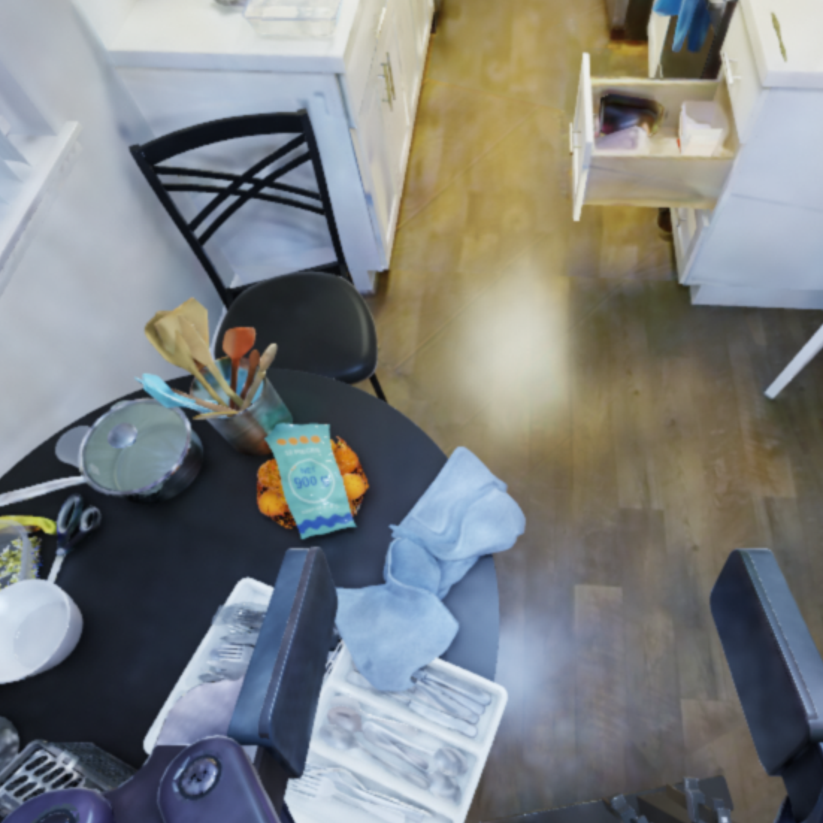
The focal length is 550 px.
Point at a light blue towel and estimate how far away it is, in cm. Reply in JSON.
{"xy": [478, 523], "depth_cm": 99.6}
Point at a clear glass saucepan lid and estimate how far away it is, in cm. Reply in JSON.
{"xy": [142, 435], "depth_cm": 100.2}
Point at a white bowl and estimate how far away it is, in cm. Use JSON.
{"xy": [14, 648], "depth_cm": 93.4}
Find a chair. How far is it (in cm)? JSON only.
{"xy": [306, 333], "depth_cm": 156.3}
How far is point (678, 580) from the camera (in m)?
1.719
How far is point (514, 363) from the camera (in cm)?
207.3
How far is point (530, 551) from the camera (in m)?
1.760
